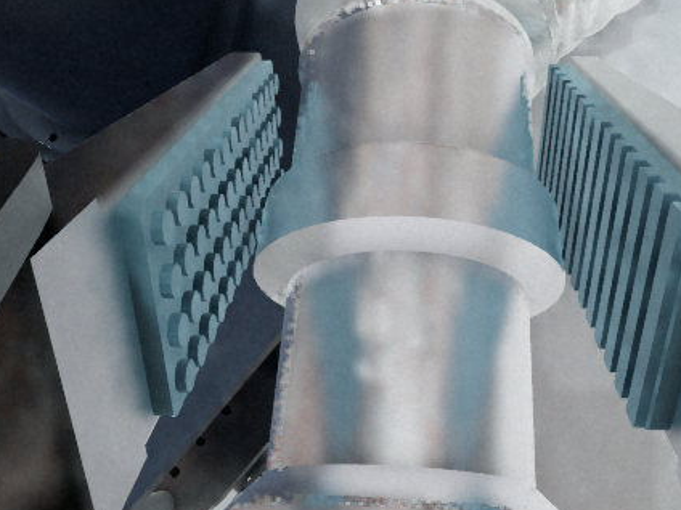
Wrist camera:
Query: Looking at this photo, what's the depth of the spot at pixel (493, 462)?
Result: 74 millimetres
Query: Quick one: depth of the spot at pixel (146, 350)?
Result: 62 millimetres
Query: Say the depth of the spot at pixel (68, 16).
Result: 366 millimetres
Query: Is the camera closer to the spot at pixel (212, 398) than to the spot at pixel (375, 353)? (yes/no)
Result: no
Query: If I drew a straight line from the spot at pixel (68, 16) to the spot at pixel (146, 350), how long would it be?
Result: 354 millimetres
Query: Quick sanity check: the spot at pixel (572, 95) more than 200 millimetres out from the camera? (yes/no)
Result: no
